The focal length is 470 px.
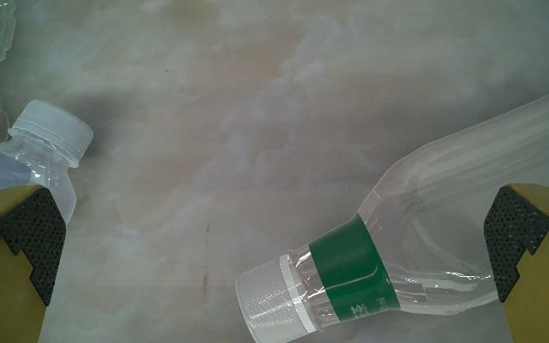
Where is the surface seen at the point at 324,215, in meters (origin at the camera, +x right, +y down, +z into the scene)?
(0.023, 0.020, 0.217)

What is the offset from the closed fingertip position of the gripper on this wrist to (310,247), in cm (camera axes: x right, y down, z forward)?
(1.3, 2.2, 7.8)

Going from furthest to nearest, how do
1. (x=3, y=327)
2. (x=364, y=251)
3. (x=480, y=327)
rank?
(x=480, y=327) → (x=364, y=251) → (x=3, y=327)

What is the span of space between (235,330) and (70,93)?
0.164 meters

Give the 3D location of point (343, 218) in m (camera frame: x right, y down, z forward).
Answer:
(0.032, 0.021, 0.215)

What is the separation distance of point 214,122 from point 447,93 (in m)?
0.118

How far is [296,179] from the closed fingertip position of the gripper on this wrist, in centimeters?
13.0

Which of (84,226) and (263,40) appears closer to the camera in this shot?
(84,226)

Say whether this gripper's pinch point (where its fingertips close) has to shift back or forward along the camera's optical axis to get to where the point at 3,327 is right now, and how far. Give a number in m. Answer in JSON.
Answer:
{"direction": "back", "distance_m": 0.019}

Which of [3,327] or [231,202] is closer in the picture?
[3,327]

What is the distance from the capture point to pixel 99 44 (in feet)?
0.919

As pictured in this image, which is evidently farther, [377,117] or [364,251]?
[377,117]

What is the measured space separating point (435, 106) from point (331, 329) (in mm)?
117

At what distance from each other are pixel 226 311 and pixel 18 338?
0.428 feet

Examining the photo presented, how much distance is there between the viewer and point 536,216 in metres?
0.080

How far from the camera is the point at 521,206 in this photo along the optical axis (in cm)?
8.4

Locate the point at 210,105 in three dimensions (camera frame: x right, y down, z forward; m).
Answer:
(-0.034, -0.035, 0.251)

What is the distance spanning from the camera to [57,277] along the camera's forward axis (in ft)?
0.740

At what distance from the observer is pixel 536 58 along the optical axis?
0.761ft

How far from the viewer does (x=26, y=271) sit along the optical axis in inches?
3.35

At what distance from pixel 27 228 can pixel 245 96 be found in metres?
0.175

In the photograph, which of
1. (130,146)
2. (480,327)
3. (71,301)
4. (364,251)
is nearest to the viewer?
(364,251)

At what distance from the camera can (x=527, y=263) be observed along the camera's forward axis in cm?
8.4

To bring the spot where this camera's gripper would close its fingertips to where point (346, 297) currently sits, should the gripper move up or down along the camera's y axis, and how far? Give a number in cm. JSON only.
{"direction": "down", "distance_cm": 3.7}

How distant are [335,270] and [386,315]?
0.157 feet

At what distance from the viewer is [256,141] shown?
23.8 centimetres

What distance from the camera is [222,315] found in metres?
0.207
